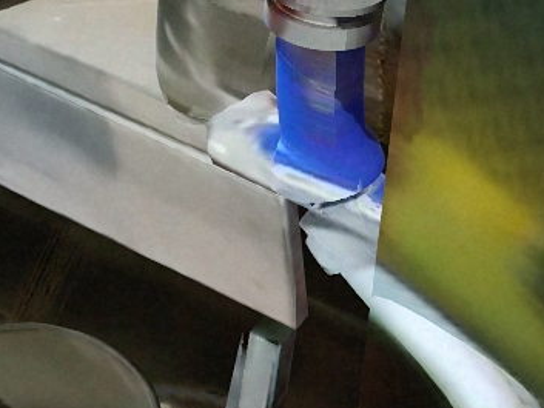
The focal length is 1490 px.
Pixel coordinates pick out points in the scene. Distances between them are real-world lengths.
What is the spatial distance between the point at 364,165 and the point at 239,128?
58 mm

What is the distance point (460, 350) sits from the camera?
600mm

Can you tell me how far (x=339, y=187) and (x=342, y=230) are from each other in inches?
0.69

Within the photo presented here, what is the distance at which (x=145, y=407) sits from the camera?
1098 mm

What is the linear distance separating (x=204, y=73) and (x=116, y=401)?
1.556 feet

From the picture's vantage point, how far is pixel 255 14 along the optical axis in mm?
702

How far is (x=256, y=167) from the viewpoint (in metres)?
0.616

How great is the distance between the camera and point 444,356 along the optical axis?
0.601 m

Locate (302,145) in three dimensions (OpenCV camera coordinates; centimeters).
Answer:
(1.2, -2.4, 60.1)

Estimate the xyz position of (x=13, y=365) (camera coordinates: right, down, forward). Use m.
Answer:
(-0.192, 0.120, 1.110)

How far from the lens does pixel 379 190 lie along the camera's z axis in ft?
2.017

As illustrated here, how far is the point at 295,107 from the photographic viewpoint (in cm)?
59.4

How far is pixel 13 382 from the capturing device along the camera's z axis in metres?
1.131

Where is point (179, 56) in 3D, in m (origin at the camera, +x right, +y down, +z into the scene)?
(-0.045, -0.072, 0.722)

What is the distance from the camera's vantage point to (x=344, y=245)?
608 mm
